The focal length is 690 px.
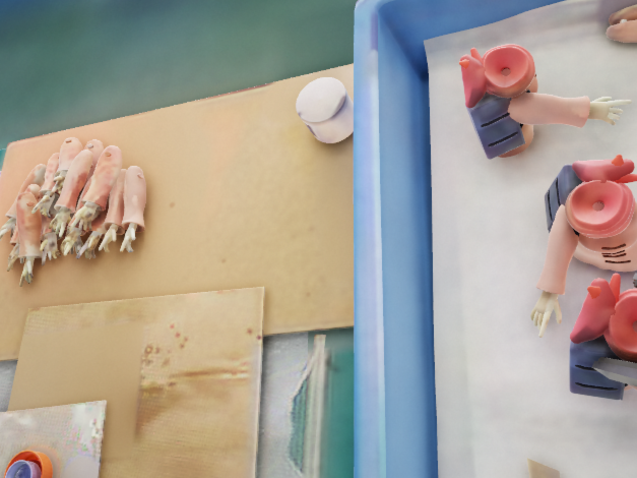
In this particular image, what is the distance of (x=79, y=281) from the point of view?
0.617m

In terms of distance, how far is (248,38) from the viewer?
0.688 metres

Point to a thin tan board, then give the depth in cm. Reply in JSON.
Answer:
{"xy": [203, 352], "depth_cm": 53.8}

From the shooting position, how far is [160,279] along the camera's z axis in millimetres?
585

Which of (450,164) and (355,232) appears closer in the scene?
(355,232)

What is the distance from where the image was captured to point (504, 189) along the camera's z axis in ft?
1.591

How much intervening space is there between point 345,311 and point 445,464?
0.432ft

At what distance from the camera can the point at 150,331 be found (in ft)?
1.848

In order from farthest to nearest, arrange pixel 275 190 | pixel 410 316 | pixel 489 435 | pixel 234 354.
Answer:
pixel 275 190
pixel 234 354
pixel 410 316
pixel 489 435

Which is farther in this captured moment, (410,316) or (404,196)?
(404,196)

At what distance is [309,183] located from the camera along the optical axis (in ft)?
1.861

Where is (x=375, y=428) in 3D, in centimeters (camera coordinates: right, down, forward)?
(3.2, 10.6, 38.9)

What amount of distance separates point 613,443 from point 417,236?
0.182m

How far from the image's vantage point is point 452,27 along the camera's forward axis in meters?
0.528

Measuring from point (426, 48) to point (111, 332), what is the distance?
0.345 m

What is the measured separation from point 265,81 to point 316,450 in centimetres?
34.6

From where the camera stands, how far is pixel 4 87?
802 millimetres

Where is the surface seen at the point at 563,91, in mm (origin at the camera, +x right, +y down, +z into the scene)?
(177, -107, 498)
